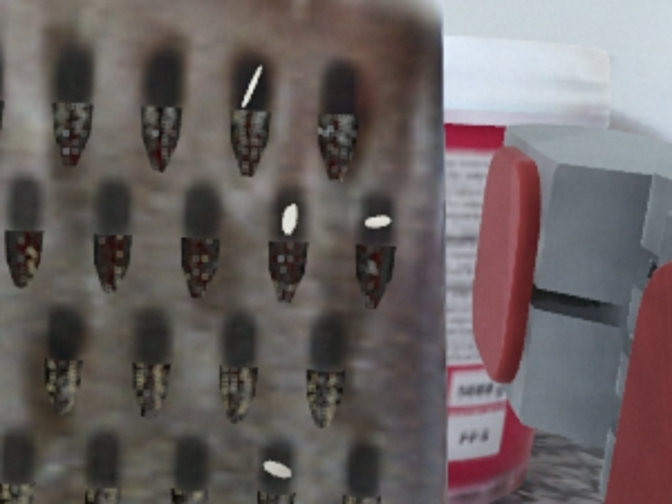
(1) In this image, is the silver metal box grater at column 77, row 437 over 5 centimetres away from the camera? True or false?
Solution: True.
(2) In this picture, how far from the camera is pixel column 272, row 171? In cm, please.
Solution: 10.9
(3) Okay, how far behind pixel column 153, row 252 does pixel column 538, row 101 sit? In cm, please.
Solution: 24.5
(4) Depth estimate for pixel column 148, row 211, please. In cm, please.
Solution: 10.7
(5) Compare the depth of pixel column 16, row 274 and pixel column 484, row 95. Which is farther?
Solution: pixel column 484, row 95
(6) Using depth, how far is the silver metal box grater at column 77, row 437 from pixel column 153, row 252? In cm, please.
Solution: 2.4
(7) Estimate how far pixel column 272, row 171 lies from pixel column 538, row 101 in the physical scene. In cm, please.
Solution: 25.9
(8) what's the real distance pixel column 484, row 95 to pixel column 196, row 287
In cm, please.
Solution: 25.1
